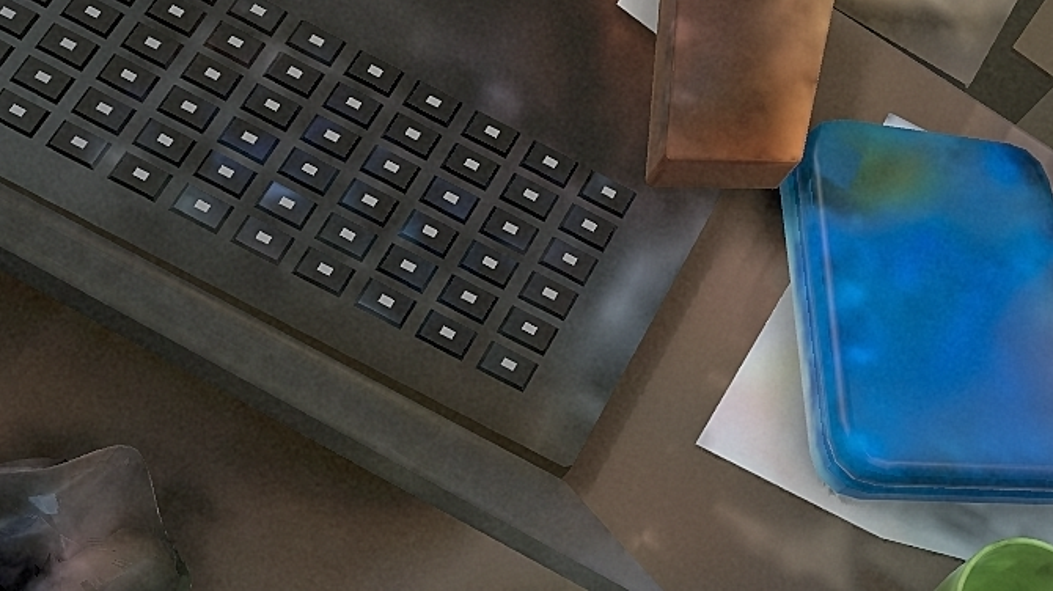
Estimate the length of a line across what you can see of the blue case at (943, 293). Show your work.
Real size ≈ 13.0 cm
Endpoints: (925, 130), (966, 502)
Size in pixels = √((966 - 925)² + (502 - 130)²) = 374 px
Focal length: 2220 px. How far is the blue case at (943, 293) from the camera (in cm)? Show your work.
Distance from the camera = focal length × real size / size in pixels = 2220 × 13.0 / 374 = 77.2 cm
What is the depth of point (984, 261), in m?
0.765
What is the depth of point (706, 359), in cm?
76.0
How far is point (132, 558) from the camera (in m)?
0.655
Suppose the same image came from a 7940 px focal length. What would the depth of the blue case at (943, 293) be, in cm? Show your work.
Distance from the camera = focal length × real size / size in pixels = 7940 × 13.0 / 374 = 276.0 cm
